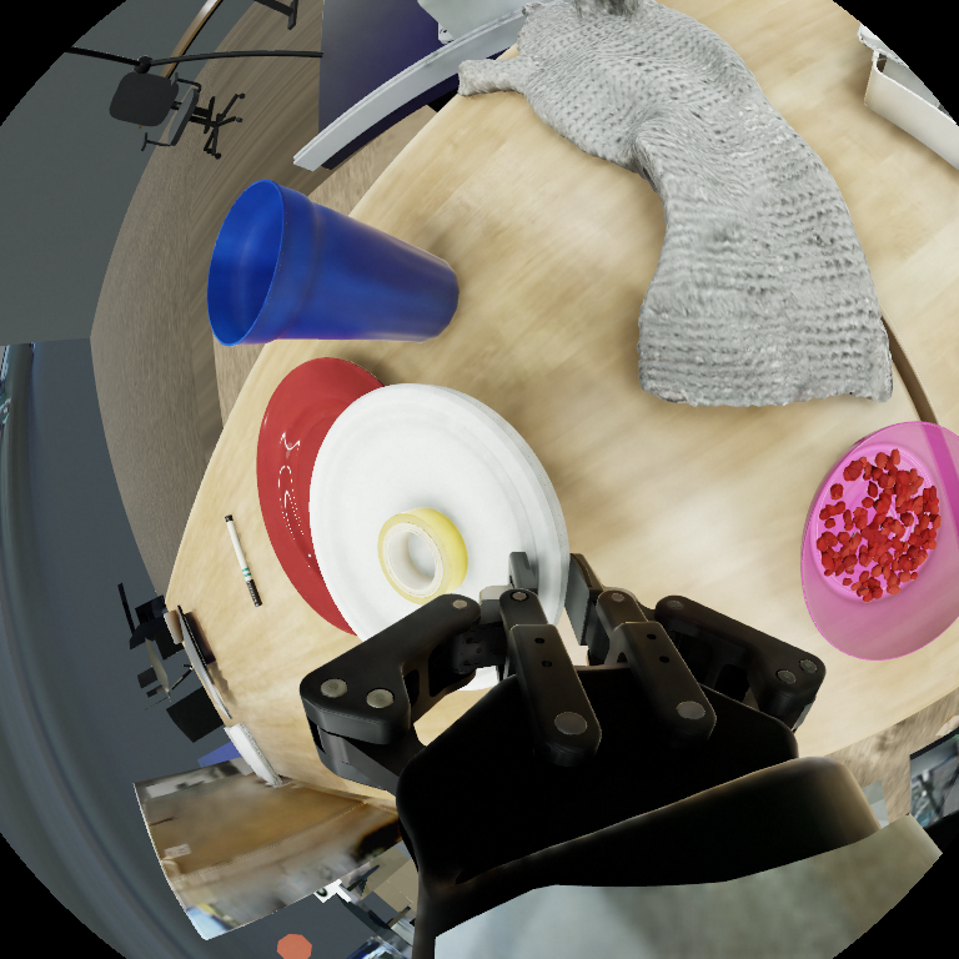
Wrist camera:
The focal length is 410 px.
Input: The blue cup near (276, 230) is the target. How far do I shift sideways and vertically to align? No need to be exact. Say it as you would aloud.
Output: Left by fifteen centimetres; up by eighteen centimetres.
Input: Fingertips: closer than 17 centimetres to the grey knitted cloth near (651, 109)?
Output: No.
